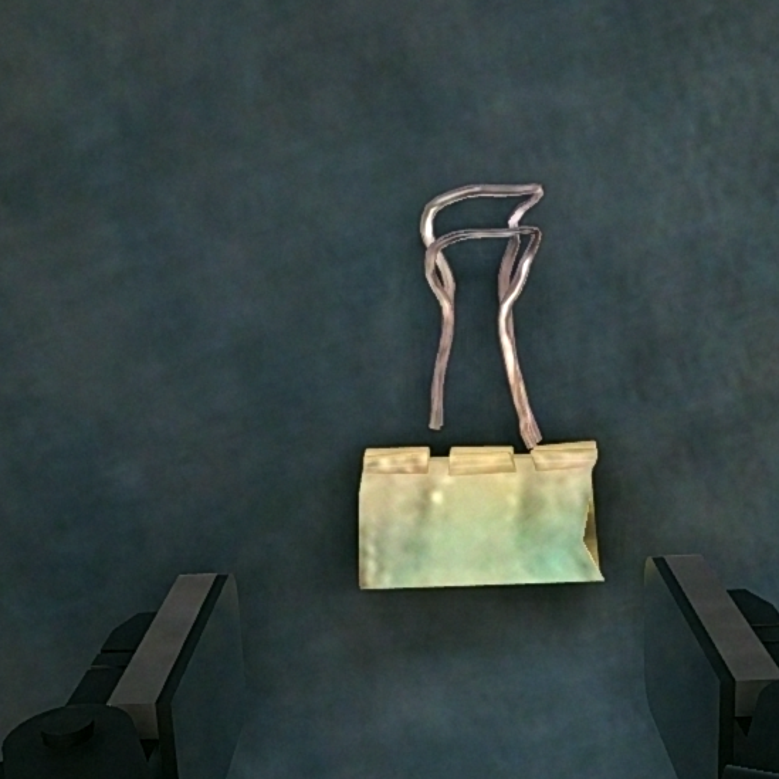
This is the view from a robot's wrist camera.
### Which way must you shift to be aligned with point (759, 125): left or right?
Right.

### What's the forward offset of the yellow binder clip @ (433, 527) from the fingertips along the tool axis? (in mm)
Roughly 13 millimeters.

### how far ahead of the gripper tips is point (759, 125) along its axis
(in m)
Roughly 0.021 meters.

